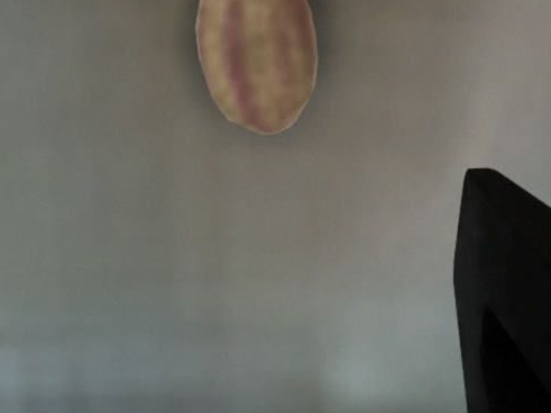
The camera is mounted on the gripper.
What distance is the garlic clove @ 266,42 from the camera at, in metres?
0.159m

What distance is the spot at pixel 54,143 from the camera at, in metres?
0.186m

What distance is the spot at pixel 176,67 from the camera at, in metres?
0.178m

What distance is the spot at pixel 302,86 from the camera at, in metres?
0.167m

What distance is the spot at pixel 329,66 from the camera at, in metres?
0.178m

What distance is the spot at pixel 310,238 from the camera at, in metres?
0.198m

